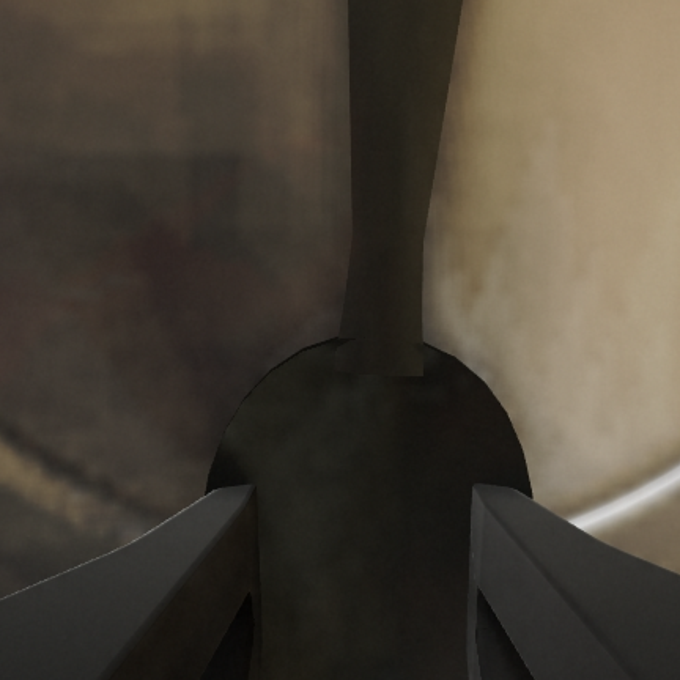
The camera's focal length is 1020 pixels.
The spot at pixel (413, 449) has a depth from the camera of 10.9 cm.
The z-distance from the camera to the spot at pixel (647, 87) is 11.7 cm.
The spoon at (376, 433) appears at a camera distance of 10.8 cm.
